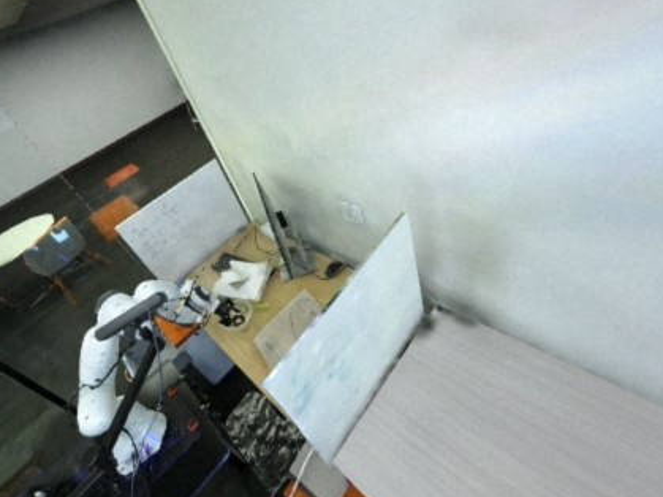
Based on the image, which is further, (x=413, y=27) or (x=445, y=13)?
(x=413, y=27)

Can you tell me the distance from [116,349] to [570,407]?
4.779ft

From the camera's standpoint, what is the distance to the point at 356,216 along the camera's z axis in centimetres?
154.2

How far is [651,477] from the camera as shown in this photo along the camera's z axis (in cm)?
107.5

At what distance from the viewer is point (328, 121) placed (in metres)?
1.222

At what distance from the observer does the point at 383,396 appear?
1331 mm

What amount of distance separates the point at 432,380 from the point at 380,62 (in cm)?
111.4

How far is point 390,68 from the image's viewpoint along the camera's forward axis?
91.6cm

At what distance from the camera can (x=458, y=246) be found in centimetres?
127.4

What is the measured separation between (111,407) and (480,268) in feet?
4.489

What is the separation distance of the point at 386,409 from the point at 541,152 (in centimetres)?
97.3

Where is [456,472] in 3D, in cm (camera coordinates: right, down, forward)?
(35.0, 64.8, 114.9)

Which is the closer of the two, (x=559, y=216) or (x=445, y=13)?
(x=445, y=13)

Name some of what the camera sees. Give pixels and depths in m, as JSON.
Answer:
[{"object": "crumpled white paper", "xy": [234, 282], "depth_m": 1.887}, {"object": "computer monitor", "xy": [280, 219], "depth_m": 1.667}]

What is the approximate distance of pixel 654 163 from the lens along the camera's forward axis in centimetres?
74.1

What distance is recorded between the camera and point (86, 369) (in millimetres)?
1003

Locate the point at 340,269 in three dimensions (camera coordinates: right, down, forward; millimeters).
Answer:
(17, 80, 1823)
